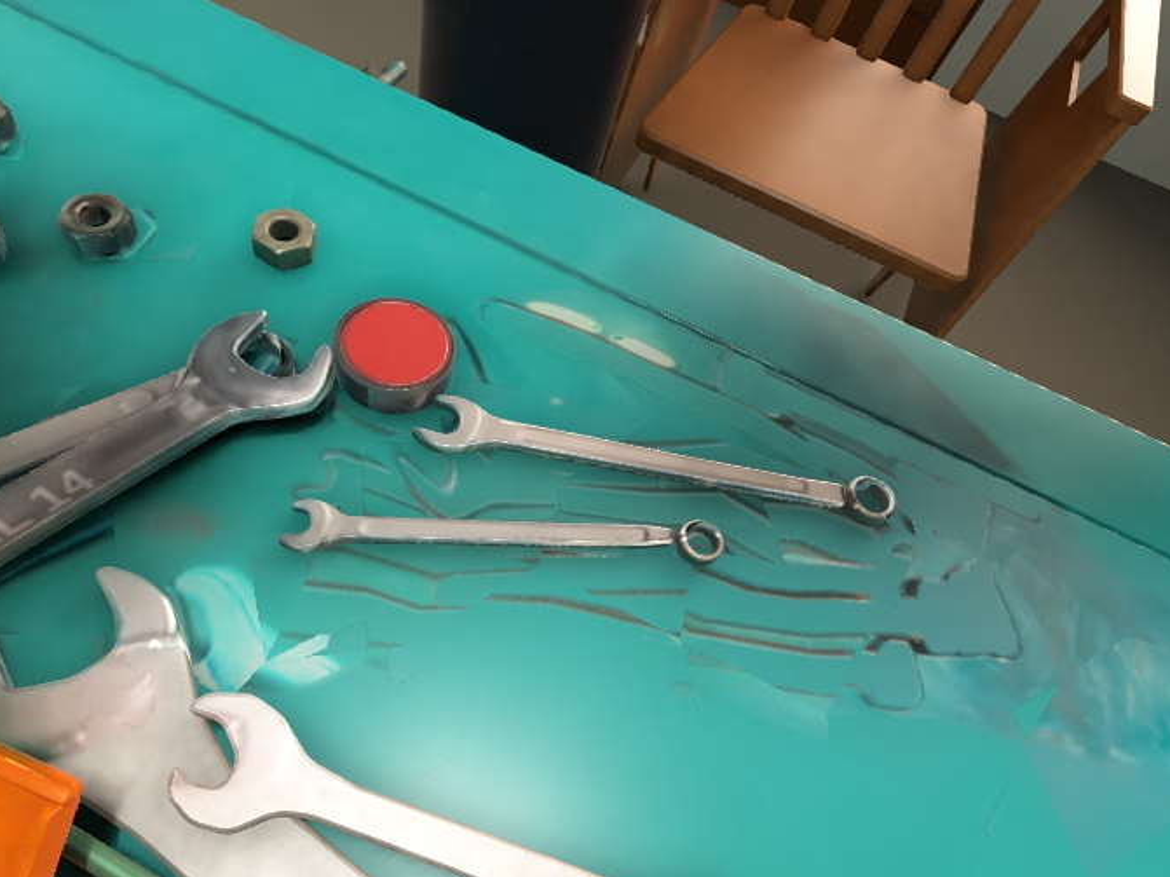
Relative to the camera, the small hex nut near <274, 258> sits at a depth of 21.5 cm.
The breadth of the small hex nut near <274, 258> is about 1.9 cm.
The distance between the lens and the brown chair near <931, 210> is 100.6 cm.
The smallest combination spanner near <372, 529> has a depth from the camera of 18.1 cm.
